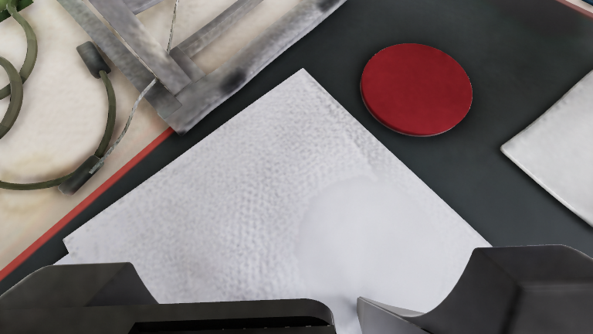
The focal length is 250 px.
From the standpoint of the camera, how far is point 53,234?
170 millimetres

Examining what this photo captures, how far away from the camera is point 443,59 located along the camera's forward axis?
20.2 centimetres

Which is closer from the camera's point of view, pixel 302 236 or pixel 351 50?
pixel 302 236

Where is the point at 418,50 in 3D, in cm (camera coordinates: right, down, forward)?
(10.2, -9.8, 20.6)

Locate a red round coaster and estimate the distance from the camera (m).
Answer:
(436,95), 0.191 m

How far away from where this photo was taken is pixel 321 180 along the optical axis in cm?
17.4

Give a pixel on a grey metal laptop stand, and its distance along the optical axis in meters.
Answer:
(198,97), 0.192 meters

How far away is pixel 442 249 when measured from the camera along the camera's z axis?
0.515 ft

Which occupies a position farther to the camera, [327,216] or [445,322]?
[327,216]

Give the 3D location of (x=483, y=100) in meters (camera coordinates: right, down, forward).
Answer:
(0.150, -0.053, 0.196)

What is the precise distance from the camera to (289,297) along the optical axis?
0.15 meters

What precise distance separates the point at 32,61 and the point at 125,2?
0.11 metres

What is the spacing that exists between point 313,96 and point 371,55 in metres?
0.07

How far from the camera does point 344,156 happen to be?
0.18 m

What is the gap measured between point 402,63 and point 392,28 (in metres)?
0.05

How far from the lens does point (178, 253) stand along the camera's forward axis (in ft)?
0.53

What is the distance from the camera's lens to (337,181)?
0.17 meters

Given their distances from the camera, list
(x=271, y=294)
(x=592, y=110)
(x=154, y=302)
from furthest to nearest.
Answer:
(x=592, y=110) → (x=271, y=294) → (x=154, y=302)

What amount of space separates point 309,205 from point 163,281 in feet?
0.34
